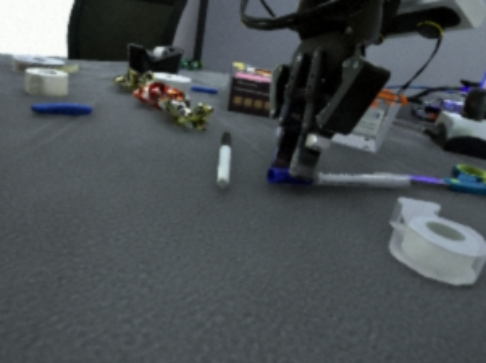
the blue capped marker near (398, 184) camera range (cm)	36.9
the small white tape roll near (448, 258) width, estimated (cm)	7.3
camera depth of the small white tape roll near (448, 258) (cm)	21.7
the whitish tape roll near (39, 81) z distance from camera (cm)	47.3
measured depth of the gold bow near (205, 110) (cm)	46.4
